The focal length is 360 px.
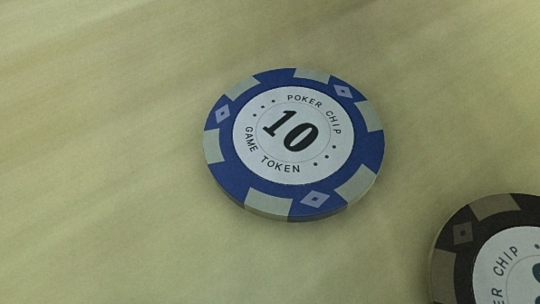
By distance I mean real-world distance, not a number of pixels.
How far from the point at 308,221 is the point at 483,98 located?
5.5 centimetres

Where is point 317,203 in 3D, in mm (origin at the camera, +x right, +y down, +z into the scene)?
(9, 9, 71)

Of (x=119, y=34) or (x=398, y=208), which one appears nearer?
(x=398, y=208)

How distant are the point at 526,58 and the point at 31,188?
0.413ft

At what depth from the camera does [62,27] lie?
0.11 metres

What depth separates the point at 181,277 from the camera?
68 mm

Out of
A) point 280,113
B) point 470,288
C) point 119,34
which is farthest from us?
point 119,34

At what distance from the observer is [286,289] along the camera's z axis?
6.6 cm

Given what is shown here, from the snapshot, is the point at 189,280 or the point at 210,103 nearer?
the point at 189,280

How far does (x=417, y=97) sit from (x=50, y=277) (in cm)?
8.7

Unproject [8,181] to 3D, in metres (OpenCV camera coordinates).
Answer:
(-0.056, 0.006, 0.080)

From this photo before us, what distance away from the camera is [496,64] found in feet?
0.31

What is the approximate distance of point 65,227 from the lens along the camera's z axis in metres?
0.07

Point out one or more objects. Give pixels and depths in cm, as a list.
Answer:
- blue chip (301, 167): 7.5 cm

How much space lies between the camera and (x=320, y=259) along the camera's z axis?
69 mm

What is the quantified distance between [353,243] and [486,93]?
5.3cm

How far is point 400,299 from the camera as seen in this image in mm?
65

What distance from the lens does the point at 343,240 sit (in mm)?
70
